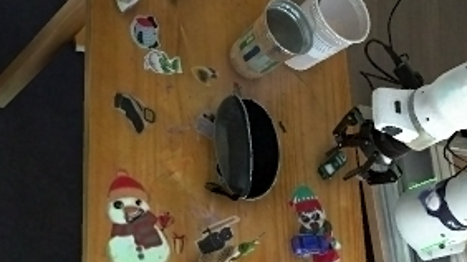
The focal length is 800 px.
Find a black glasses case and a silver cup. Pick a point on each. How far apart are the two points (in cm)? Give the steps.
Black glasses case: at (247, 166), depth ≈ 118.9 cm
Silver cup: at (293, 30), depth ≈ 130.4 cm
Difference in the image plane ≈ 23.9 cm
Depth difference = 130.4 - 118.9 = 11.5 cm
Total distance = √(difference in the image plane² + depth difference²) = √(23.9² + 11.5²) = 26.5 cm
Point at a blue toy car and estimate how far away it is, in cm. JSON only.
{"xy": [307, 244], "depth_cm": 128.4}
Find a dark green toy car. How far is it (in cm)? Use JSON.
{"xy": [327, 173], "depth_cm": 137.2}
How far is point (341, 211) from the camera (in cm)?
138.8
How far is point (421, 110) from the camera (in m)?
1.193
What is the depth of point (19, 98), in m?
1.642
